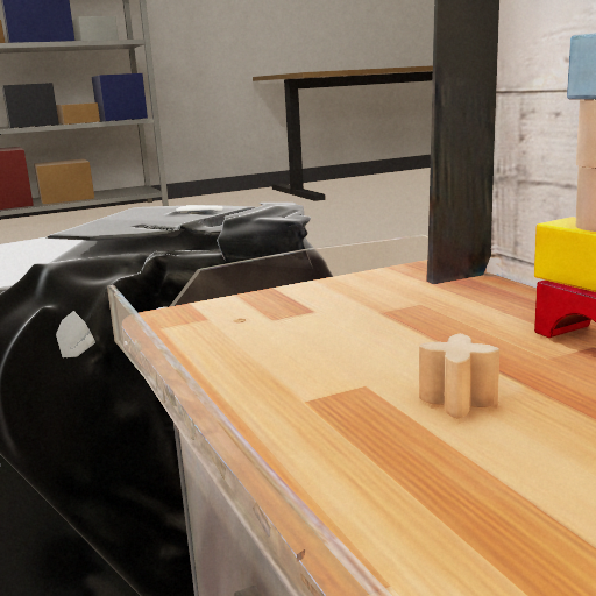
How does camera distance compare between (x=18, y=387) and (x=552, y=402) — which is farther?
(x=18, y=387)

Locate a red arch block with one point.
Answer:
(569, 307)

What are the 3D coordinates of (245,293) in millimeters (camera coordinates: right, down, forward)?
(-36, -3, 468)

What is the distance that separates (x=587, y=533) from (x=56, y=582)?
21.23 inches

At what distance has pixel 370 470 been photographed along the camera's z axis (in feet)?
0.813

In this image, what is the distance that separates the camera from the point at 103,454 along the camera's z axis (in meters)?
0.576

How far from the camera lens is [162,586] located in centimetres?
65.4

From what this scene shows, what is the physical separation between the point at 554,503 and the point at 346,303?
0.748ft

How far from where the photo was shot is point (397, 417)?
28.6 cm

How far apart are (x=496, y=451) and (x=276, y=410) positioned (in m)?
0.093

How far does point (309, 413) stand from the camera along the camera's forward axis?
0.962 ft

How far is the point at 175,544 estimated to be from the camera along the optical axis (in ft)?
2.102

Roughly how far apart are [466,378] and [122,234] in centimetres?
39.5

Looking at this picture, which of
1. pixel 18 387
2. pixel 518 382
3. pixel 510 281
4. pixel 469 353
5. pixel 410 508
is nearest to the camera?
pixel 410 508

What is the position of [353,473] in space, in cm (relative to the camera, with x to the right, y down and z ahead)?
(2.0, 6.3, 24.7)

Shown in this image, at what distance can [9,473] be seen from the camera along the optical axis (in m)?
0.569

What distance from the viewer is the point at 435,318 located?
0.399 meters

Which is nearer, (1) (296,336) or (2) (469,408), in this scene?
(2) (469,408)
